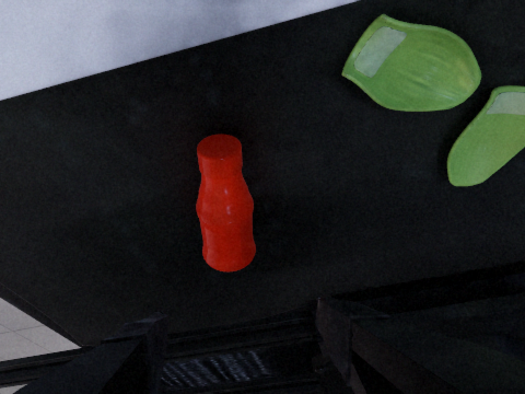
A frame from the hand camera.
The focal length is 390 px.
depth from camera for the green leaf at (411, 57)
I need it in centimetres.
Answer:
I'd estimate 15.5 cm.
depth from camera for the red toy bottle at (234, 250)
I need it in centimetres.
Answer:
I'd estimate 20.4 cm.
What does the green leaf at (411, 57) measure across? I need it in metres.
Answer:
The green leaf at (411, 57): about 0.035 m.
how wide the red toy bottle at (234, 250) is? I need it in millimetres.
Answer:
Around 27 mm across.
